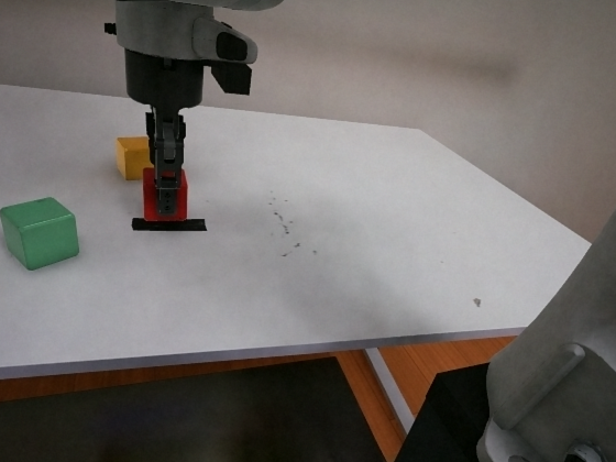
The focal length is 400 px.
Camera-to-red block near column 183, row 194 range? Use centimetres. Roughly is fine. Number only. 46
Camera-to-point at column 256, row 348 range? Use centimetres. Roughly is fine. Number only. 35
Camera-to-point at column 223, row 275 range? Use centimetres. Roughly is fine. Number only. 43
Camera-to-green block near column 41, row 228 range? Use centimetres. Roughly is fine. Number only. 37
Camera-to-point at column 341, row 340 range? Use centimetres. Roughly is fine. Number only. 38
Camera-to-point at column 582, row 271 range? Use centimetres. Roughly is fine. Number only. 23
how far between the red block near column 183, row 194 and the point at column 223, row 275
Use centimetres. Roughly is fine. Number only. 11
